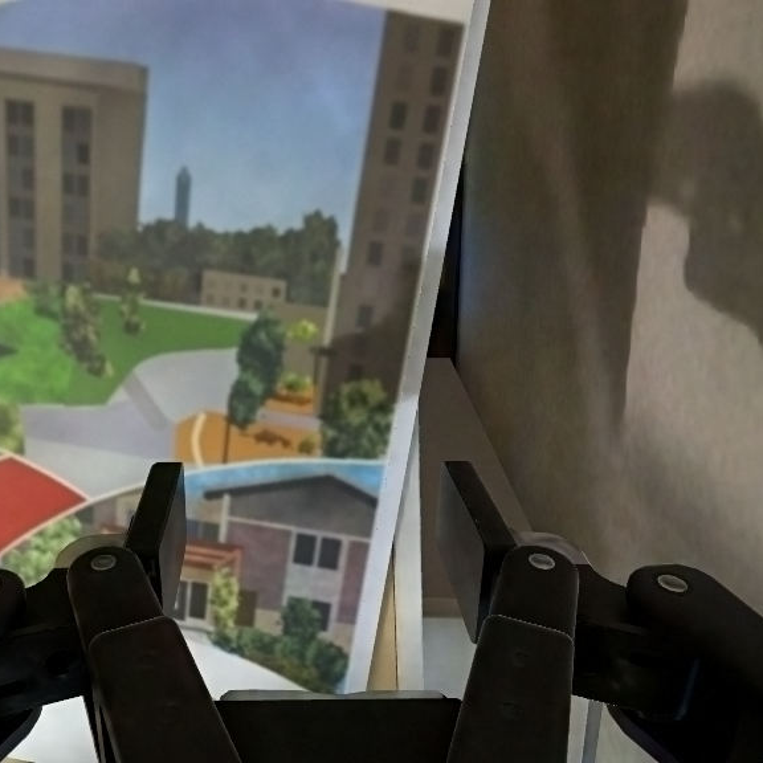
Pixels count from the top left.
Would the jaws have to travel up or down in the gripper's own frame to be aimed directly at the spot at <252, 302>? Up
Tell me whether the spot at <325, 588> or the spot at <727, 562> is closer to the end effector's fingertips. The spot at <325, 588>
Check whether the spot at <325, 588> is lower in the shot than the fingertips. Yes
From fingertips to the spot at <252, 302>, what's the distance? Around 0.053m
